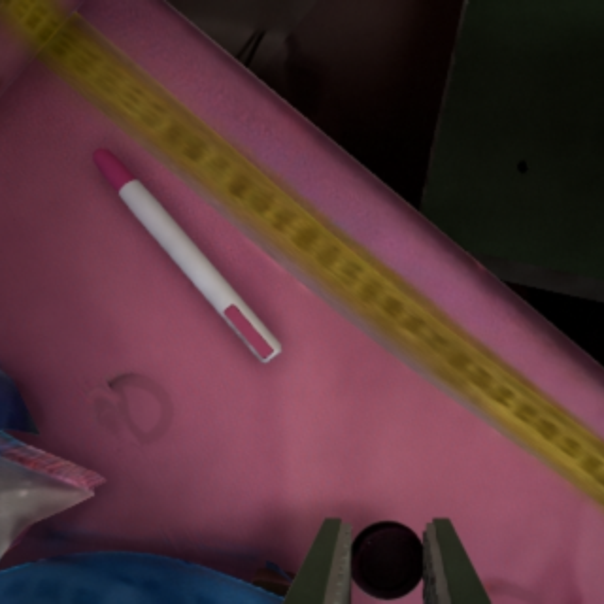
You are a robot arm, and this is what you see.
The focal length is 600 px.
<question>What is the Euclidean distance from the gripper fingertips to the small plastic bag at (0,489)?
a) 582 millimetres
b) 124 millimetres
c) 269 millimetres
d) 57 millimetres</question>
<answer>b</answer>
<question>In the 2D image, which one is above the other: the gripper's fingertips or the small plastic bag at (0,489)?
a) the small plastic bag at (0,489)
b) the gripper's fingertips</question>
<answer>a</answer>
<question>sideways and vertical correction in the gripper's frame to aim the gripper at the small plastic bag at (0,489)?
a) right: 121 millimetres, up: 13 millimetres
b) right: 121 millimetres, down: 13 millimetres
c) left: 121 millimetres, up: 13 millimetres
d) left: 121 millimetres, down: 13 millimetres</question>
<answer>c</answer>
